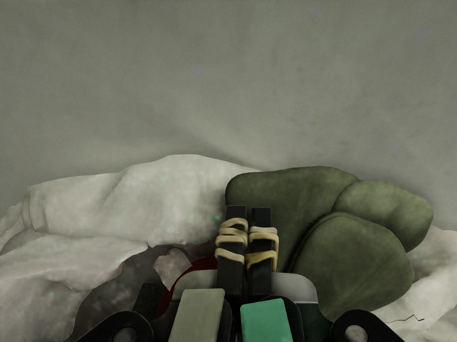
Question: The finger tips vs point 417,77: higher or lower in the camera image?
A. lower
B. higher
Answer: A.

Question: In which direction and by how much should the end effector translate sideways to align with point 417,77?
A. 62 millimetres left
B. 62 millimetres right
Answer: B.

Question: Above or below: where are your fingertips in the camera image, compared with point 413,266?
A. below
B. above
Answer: B.

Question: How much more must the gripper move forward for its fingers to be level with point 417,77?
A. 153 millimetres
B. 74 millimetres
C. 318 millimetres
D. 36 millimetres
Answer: D.

